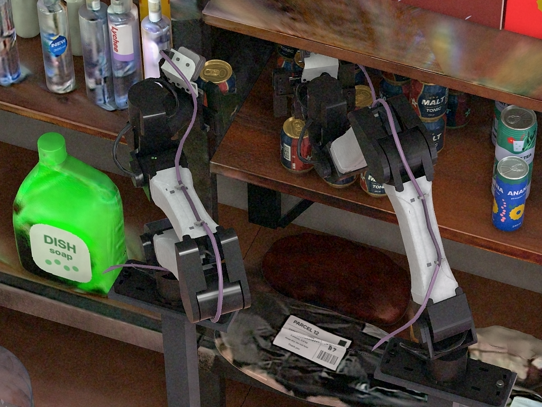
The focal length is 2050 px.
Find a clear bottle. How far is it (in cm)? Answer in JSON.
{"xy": [49, 16], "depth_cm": 355.5}
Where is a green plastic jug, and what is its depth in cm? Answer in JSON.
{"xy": [52, 203], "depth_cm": 388.8}
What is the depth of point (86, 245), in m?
3.902
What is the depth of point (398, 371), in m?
3.211
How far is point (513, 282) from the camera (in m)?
4.021
